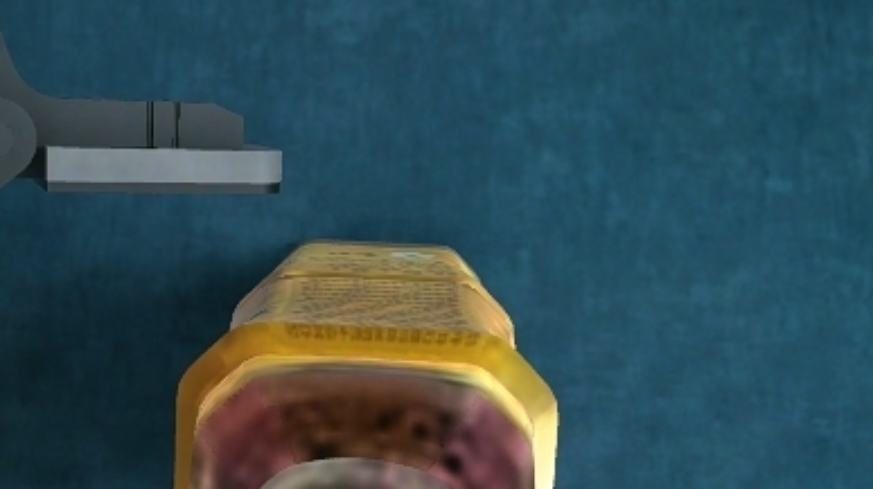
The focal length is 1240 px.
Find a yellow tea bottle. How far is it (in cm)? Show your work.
Pixel: (337, 332)
Opposite edges: (176, 446), (554, 474)
Size in pixels = √((554 - 176)² + (474 - 446)²) = 379 px
True size ≈ 6.0 cm
Distance = focal length × true size / size in pixels = 1240 × 6.0 / 379 = 19.6 cm
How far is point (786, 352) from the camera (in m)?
0.328
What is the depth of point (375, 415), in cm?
17.7
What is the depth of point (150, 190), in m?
0.189
